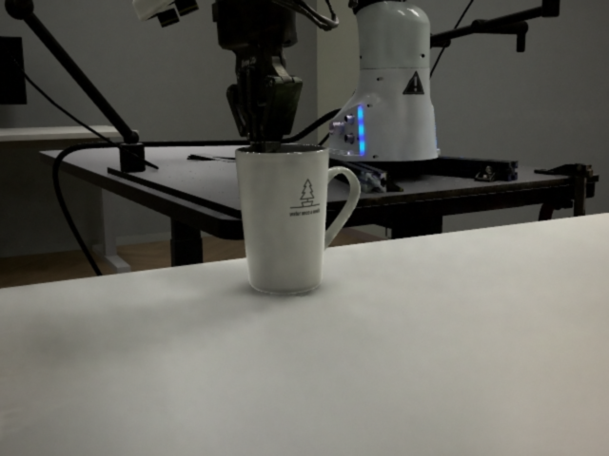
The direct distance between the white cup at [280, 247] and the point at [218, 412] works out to 0.237 metres.
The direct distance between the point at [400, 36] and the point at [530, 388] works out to 0.745 metres.
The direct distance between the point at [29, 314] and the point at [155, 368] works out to 0.176 metres.
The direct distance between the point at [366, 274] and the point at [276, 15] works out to 0.262 metres.
